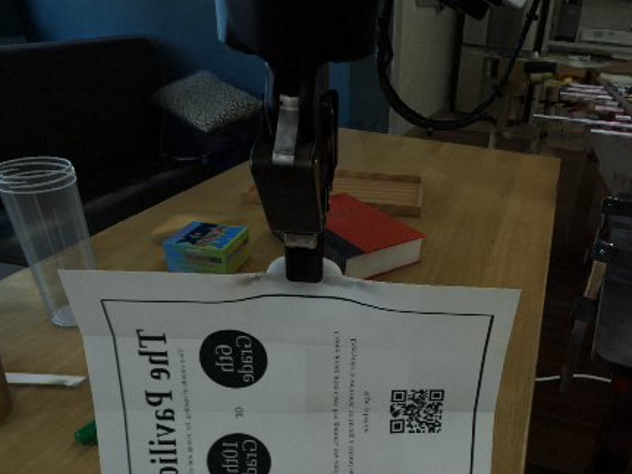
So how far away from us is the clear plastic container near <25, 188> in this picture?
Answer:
~0.654 m.
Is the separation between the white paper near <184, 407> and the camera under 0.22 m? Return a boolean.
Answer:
False
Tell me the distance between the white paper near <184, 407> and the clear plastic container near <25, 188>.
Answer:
~0.386 m.
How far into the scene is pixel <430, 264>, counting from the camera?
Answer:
~0.859 m.
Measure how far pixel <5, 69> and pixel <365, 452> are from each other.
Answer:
~2.001 m.
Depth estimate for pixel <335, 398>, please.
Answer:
~0.363 m.
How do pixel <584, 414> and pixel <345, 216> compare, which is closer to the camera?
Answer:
Pixel <345, 216>.
